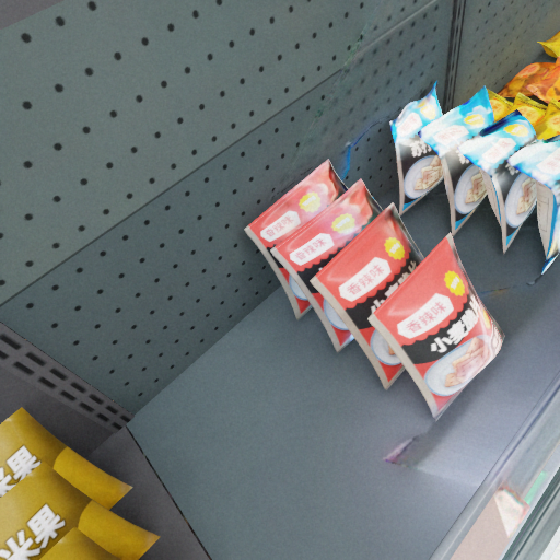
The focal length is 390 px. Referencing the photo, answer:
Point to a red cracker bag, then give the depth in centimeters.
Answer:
[452, 319], 36.5 centimeters

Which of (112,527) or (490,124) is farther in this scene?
(490,124)

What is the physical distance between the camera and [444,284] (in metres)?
0.372

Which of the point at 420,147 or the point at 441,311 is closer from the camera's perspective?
the point at 441,311

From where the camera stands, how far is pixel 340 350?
49.8 centimetres

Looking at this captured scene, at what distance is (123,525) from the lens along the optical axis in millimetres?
378

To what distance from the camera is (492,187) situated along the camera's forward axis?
1.619 ft

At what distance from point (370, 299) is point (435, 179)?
0.942ft

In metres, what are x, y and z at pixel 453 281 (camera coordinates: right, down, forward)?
(0.167, 0.002, 0.377)

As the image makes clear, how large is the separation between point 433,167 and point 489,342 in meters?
0.286

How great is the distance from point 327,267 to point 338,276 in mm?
14

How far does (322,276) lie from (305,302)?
13.9 cm

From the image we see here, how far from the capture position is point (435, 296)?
365 mm

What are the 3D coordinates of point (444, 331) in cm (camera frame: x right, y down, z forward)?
(15.3, 4.8, 36.4)

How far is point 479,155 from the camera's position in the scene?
46.0 cm

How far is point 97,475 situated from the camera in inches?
16.41

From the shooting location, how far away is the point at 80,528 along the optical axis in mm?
338

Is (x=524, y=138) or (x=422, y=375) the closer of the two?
(x=422, y=375)
